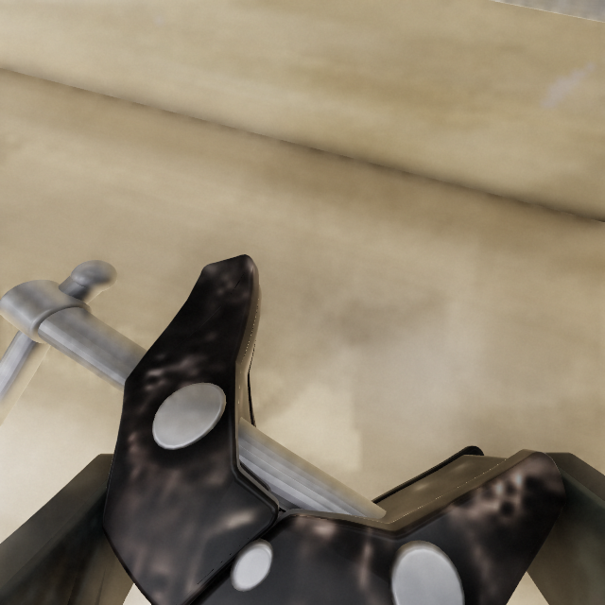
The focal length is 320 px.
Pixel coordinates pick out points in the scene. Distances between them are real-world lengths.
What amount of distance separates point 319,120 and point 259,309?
108 mm

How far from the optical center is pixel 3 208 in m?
0.138

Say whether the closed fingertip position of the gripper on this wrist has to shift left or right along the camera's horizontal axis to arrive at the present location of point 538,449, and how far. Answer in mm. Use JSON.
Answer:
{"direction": "right", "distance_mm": 72}

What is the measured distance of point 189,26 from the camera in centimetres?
12.0

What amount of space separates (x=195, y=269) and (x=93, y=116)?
10.4 cm

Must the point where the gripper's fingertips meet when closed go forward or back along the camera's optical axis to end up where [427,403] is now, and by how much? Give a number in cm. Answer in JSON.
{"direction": "forward", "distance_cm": 4.8}

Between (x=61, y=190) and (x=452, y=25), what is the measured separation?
162 millimetres

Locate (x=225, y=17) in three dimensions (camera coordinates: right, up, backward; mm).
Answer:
(-27, 100, -113)

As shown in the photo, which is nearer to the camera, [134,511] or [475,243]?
[134,511]

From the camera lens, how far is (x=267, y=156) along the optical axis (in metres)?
0.150

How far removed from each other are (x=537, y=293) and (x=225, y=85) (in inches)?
6.09

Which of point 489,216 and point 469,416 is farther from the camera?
point 489,216

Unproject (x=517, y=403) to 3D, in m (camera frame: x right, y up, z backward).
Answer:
(0.075, -0.035, -0.112)

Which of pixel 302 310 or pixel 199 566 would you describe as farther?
pixel 302 310

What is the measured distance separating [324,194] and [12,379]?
0.122m

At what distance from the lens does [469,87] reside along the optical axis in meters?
0.108

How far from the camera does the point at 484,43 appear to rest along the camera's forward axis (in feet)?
0.317

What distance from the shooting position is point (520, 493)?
0.047 meters

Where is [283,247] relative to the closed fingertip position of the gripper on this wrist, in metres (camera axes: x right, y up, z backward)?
(-0.014, 0.059, -0.069)

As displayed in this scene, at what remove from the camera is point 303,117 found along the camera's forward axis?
13.9cm

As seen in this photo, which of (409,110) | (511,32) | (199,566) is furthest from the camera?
(409,110)

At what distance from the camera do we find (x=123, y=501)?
45 millimetres

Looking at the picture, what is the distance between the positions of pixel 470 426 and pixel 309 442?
55 millimetres

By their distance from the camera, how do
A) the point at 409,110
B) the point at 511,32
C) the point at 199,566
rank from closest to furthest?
the point at 199,566 → the point at 511,32 → the point at 409,110

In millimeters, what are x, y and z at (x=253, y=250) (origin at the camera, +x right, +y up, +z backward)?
(-20, 21, -132)

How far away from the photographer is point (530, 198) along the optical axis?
0.460 ft

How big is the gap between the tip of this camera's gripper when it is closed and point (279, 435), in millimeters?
46
